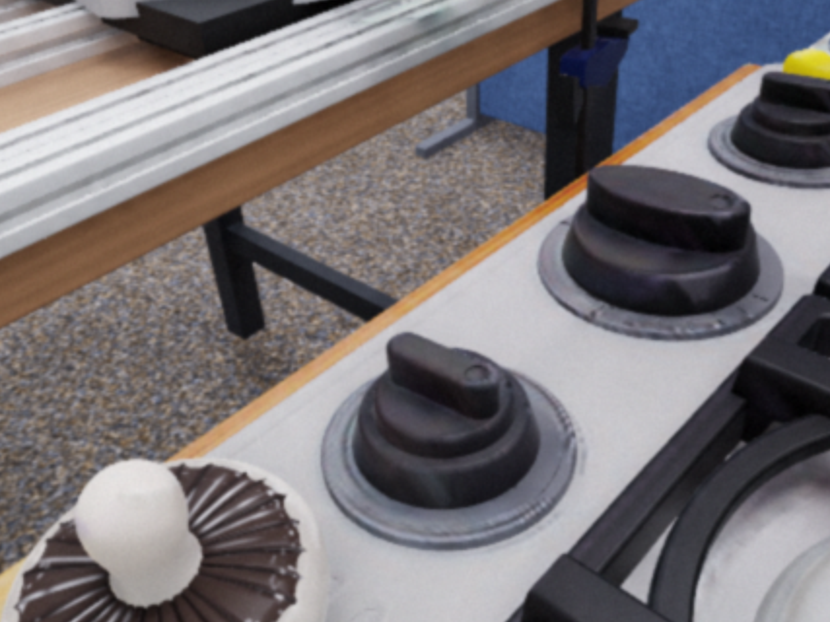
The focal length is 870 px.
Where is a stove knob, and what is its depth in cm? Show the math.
Pixel: (691, 228)
Opposite edges: (571, 221), (760, 268)
Size in pixels = sqrt((760 - 571)**2 + (268 - 221)**2) = 195 px
Physical size ~ 4.5 cm
Distance from the camera = focal length * physical size / size in pixels = 870 * 4.5 / 195 = 20.1 cm
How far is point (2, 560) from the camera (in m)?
0.82
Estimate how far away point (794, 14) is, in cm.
107.5
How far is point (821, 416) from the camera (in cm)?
15.1
